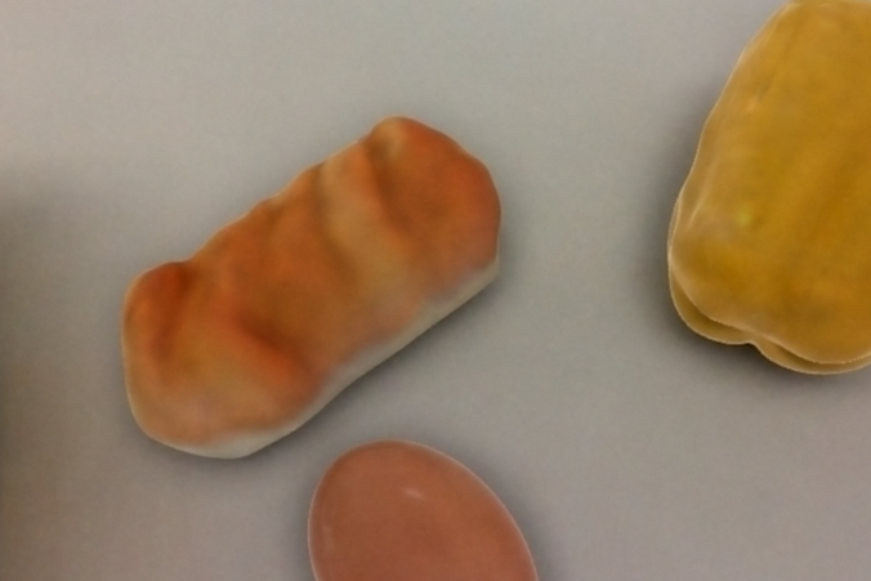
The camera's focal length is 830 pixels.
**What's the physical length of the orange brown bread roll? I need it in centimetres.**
11.0 cm

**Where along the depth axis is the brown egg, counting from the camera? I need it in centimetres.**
16.7 cm

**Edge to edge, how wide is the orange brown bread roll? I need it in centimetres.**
5.5 cm

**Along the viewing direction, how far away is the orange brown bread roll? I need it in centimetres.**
22.0 cm

